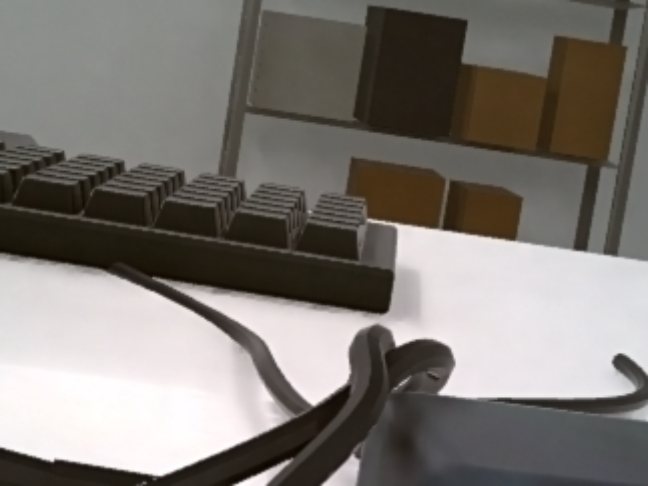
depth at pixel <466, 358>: 53.1 centimetres
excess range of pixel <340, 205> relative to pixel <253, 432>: 25.7 centimetres
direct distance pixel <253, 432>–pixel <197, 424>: 1.0 centimetres
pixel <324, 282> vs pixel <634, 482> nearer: pixel <634, 482>
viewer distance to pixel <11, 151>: 66.5 centimetres
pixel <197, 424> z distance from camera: 39.8 centimetres
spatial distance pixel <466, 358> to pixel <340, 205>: 13.4 centimetres
